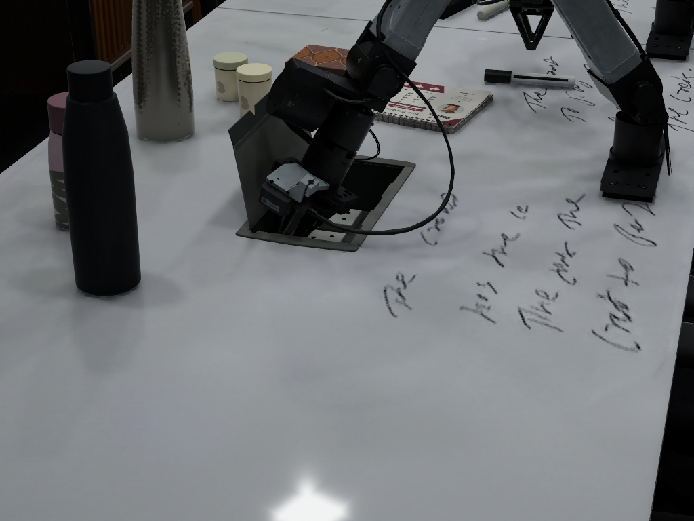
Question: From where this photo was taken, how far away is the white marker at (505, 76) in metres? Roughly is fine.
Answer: 2.1 m

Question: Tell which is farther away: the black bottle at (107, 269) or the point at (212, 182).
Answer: The point at (212, 182)

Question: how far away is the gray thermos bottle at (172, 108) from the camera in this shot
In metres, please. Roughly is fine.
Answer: 1.9 m

